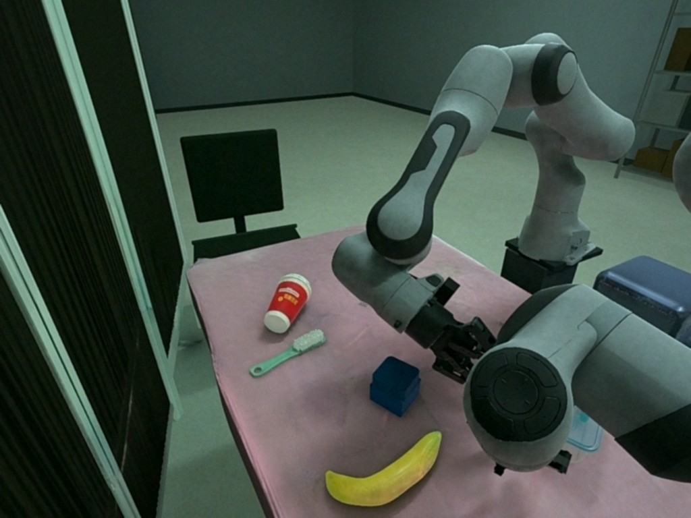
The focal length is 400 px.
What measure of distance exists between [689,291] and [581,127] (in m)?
0.462

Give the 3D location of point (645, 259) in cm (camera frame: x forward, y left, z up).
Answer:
(107.0, -79.4, -0.1)

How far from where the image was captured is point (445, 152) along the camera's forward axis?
61.5 centimetres

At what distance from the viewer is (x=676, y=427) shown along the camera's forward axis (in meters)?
0.289

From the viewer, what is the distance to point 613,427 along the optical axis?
32.8 cm

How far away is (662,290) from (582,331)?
823 millimetres

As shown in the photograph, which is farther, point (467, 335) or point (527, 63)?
point (527, 63)

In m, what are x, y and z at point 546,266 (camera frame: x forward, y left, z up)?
(1.093, -0.545, -0.021)

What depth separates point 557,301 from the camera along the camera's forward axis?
0.359 m

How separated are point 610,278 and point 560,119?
41.9 centimetres

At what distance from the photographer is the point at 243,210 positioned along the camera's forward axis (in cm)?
185.5

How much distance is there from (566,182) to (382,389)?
720mm

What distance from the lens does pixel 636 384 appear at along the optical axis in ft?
1.014

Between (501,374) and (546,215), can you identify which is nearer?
(501,374)

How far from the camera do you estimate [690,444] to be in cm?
28.3

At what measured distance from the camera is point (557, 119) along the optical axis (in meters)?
0.894

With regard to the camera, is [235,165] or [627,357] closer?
[627,357]
